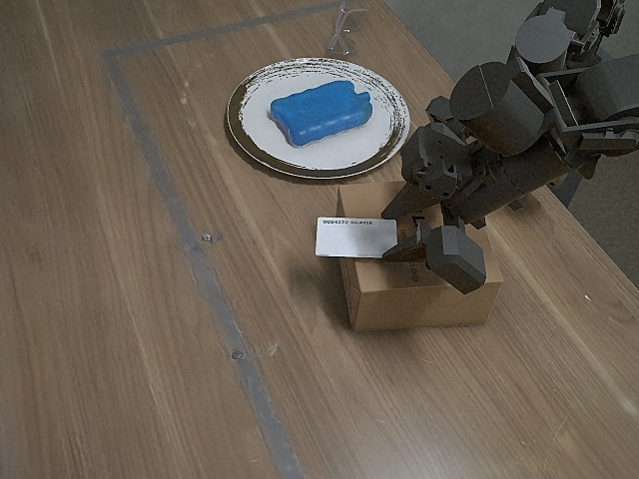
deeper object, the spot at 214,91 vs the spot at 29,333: spot at 214,91
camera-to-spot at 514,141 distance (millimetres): 549
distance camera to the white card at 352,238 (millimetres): 704
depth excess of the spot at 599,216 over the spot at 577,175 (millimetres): 809
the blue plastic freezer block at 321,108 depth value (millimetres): 936
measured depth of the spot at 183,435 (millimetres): 659
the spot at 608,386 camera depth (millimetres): 712
